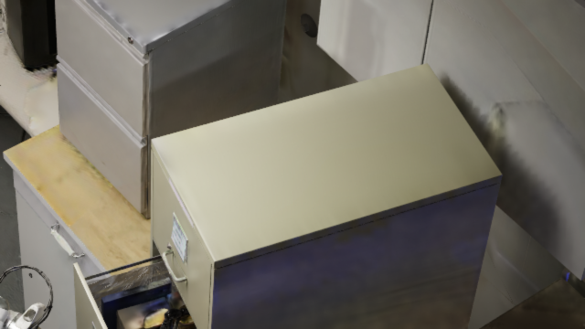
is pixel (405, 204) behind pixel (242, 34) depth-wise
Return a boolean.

False

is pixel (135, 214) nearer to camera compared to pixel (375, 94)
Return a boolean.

False

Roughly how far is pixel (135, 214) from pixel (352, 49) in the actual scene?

79 centimeters.

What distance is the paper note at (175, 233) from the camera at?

412 centimeters.

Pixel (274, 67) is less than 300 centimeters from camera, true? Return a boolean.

False

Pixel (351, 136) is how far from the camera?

417 centimeters.

